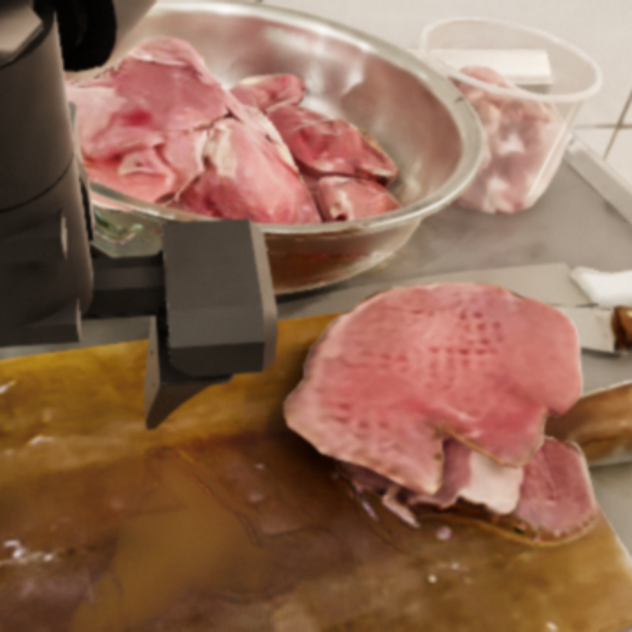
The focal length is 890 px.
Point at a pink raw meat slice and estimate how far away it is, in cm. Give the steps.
Location: (378, 357)
Edges: (325, 331), (543, 425)
Size in pixels = sqrt((543 - 325)^2 + (425 - 331)^2) = 237 px
Actual size ≈ 12.4 cm
Depth = focal length * actual size / size in pixels = 890 * 12.4 / 237 = 46.6 cm
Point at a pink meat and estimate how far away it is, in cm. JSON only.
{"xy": [527, 201], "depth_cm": 73.9}
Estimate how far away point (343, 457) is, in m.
0.44
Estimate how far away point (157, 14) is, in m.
0.72
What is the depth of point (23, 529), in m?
0.41
